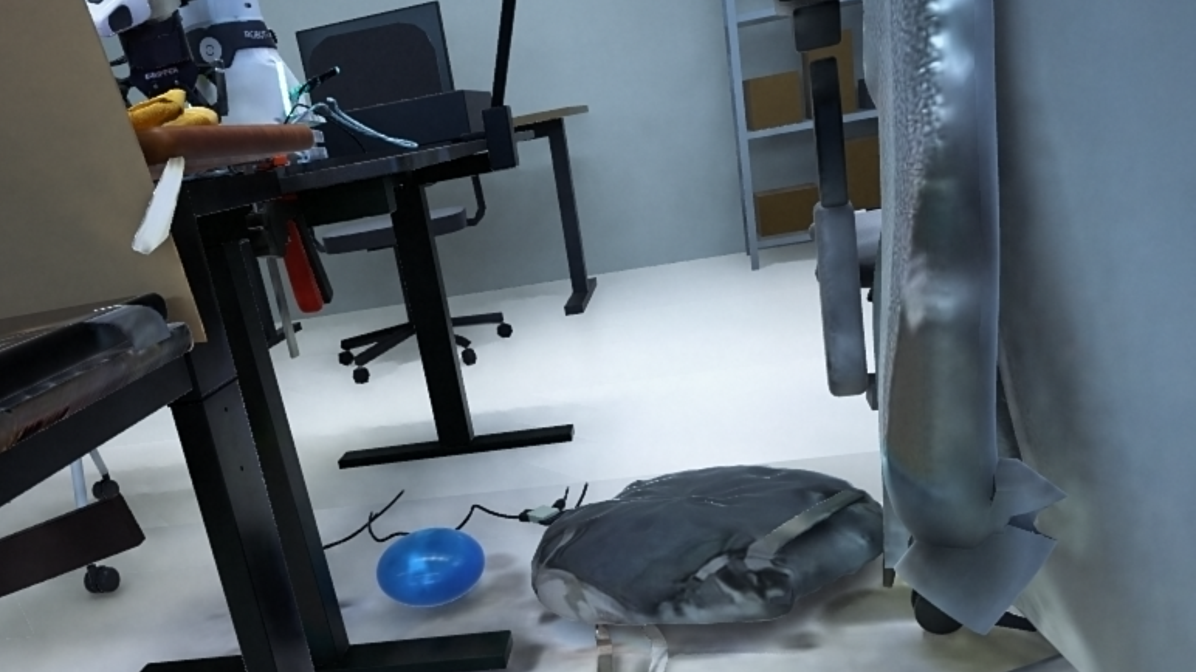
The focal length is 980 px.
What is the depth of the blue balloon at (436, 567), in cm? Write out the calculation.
True span ≈ 17.4 cm
Edges: (376, 567), (484, 567)
Apparent span = 484 − 376 = 108 px
Distance from the camera = focal length × true span ÷ apparent span = 980 × 17.4 ÷ 108 = 157.9 cm
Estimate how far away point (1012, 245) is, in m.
0.566
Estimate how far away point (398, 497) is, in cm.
212.1
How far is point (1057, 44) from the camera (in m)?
0.516
